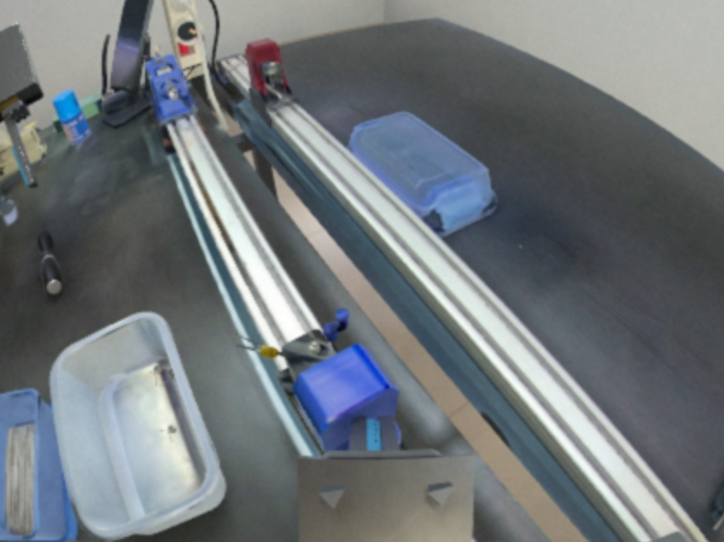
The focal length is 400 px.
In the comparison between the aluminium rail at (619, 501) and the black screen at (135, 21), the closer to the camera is the aluminium rail.
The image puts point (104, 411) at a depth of 0.25m.
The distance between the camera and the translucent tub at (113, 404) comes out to 0.25m.
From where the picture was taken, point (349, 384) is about 0.15m away.
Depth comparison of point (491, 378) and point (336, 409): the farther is point (491, 378).
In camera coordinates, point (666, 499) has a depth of 0.17m.
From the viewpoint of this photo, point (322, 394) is 0.15m away.
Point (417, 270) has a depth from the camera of 0.29m.
